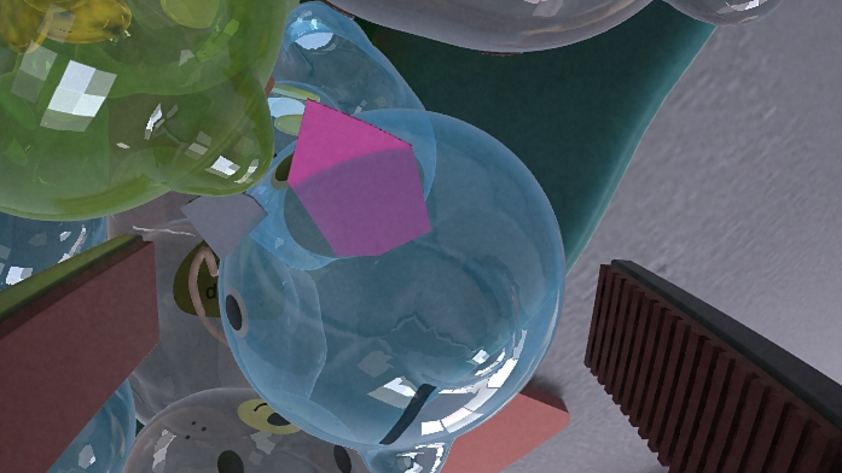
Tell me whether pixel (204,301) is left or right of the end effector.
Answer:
Aligning the TCP with pixel (204,301) requires a shift to the left.
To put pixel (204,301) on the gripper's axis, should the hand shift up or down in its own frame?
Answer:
To aim directly at pixel (204,301), the end effector must shift, in its own frame, down.
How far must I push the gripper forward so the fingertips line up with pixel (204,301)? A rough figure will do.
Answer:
Measured along the approach axis, the fingertips are short of pixel (204,301) by 5 cm.
